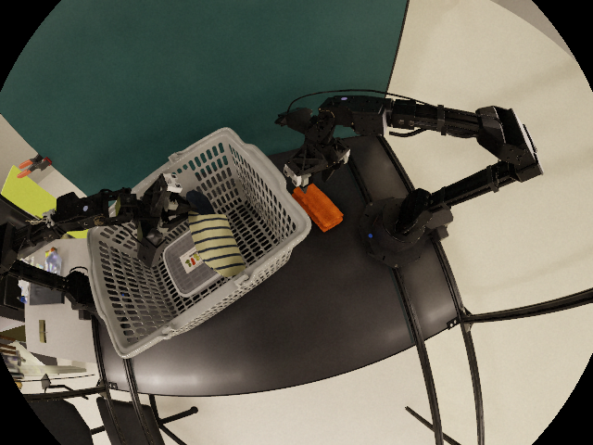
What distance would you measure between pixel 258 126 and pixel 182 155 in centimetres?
28.4

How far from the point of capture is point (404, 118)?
26.7 centimetres

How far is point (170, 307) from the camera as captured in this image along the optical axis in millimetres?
548

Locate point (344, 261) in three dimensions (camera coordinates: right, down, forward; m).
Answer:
(0.129, 0.107, 0.589)

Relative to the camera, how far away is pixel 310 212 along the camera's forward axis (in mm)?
633

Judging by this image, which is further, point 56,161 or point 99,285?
point 56,161

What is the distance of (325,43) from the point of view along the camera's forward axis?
1.417ft

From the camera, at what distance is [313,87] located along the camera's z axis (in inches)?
21.98

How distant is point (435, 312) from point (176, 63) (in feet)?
3.07

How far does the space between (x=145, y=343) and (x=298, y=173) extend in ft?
1.38

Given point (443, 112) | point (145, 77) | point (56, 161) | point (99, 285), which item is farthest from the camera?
point (56, 161)

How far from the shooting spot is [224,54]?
1.327 feet

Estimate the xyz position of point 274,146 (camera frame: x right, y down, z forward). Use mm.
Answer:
(-73, -258, 720)

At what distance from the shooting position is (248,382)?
18.27 inches

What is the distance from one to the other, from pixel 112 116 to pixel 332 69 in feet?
2.06

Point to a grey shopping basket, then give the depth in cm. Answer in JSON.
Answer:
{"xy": [223, 293], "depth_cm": 32.4}

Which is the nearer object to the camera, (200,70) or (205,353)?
(200,70)

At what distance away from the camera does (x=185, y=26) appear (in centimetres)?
30.6
